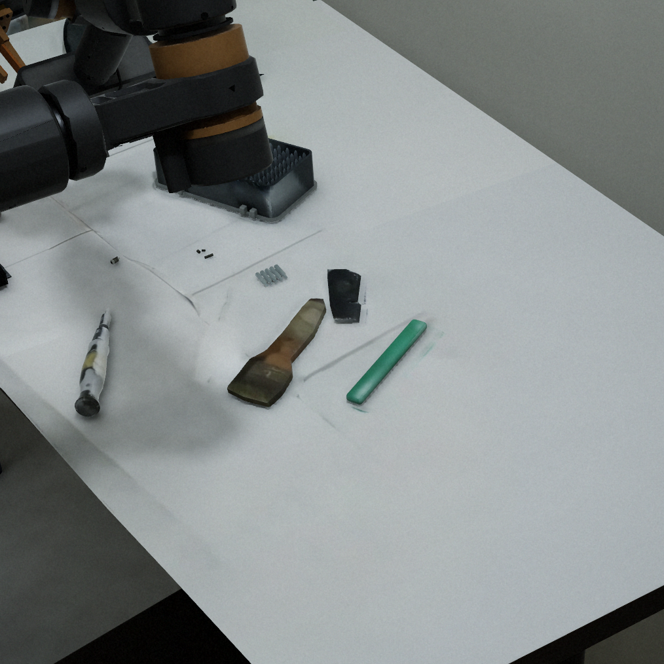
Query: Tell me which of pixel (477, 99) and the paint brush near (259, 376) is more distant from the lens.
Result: pixel (477, 99)
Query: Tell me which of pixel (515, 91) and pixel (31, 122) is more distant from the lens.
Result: pixel (515, 91)
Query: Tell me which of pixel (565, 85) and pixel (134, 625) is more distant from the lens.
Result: pixel (565, 85)
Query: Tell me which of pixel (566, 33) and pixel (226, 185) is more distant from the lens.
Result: pixel (566, 33)
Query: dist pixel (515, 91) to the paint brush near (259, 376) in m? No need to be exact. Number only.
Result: 0.8
